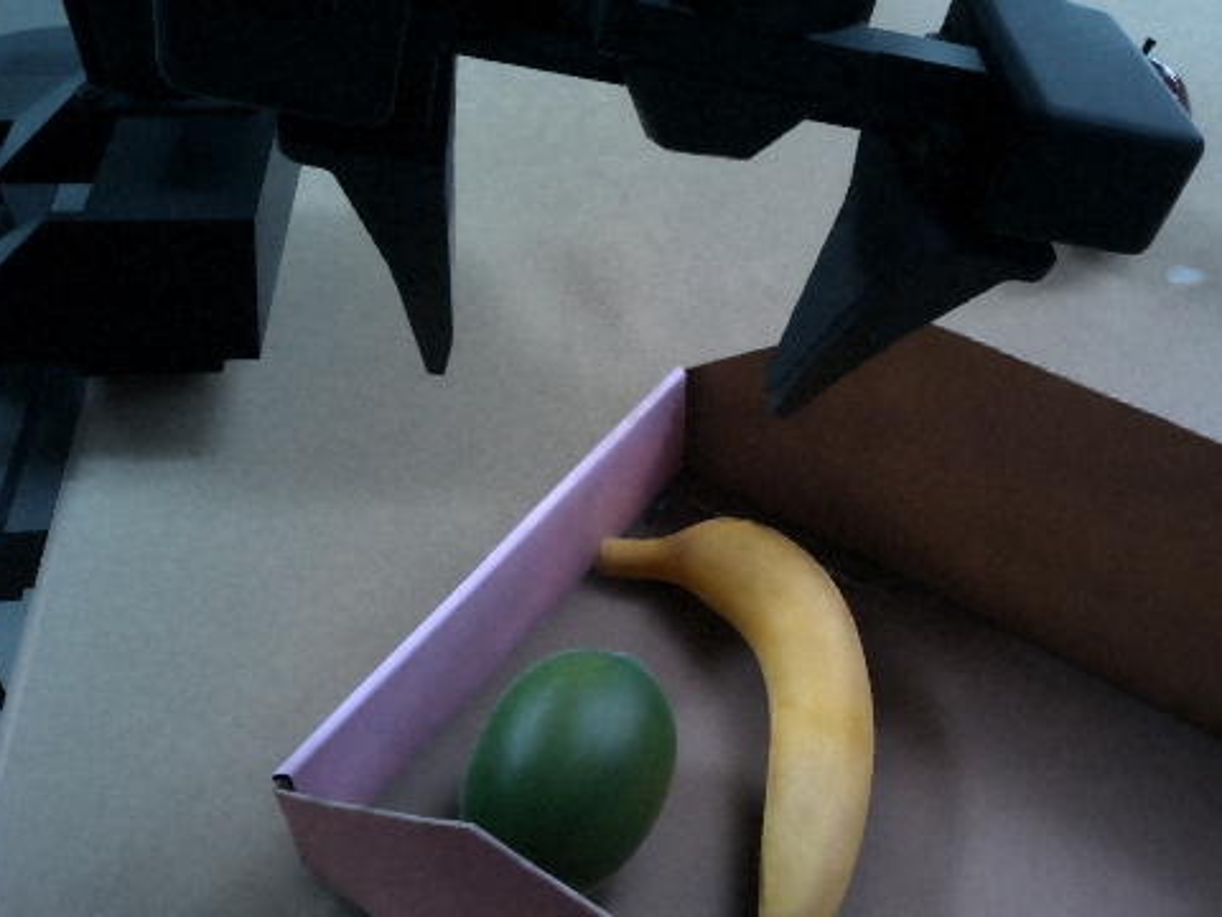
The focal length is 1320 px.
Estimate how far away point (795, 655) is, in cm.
41.3
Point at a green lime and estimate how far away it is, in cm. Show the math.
Pixel: (596, 770)
Endpoints: (494, 705), (661, 808)
Span in pixels = √((661 - 494)² + (808 - 705)²) = 196 px
Real span ≈ 5.6 cm
Depth = focal length × real span / span in pixels = 1320 × 5.6 / 196 = 37.7 cm
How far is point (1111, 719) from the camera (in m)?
0.445
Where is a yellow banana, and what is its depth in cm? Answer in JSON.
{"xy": [833, 714], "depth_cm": 39.9}
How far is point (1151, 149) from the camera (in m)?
0.240
